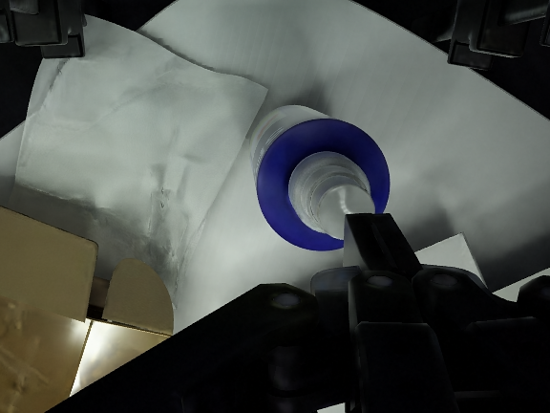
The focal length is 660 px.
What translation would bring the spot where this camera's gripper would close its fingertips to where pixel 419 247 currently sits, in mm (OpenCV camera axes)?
(64, 14, 229)

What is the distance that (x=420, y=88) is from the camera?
38.3 centimetres

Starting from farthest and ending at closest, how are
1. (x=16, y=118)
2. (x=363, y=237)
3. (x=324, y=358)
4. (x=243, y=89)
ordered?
(x=16, y=118) > (x=243, y=89) > (x=363, y=237) > (x=324, y=358)

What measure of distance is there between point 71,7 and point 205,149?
0.372 ft

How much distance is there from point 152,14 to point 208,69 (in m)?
0.736

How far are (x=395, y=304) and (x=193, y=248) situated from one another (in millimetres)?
283

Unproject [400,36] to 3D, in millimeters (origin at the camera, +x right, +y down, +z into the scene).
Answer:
(71, -96, 377)

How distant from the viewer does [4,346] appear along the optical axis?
33.1 centimetres

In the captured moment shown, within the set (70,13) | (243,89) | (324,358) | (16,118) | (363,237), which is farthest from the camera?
(16,118)

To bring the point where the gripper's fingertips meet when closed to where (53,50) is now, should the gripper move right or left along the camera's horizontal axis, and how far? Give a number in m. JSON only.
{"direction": "left", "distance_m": 0.127}

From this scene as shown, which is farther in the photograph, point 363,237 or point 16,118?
point 16,118

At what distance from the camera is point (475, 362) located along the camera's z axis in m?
0.101

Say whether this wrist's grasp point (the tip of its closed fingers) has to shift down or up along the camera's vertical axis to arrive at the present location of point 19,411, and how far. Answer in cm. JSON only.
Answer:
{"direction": "down", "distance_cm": 9.5}

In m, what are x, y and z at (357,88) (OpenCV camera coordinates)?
(0.047, -0.068, 0.381)

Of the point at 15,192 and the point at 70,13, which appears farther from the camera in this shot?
the point at 15,192

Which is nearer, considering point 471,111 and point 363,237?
point 363,237

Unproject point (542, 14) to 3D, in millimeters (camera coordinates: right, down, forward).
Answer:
(96, -69, 241)

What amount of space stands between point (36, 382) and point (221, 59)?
199mm

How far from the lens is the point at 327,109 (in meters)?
0.382

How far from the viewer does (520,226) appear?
0.402m

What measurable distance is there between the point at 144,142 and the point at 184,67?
0.048m

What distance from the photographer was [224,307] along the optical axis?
0.379 ft

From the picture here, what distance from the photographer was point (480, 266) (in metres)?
0.405

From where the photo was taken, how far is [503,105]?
388 millimetres

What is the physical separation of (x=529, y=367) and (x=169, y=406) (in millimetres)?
49

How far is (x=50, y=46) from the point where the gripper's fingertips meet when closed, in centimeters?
20.6

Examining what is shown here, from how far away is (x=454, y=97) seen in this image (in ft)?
1.265
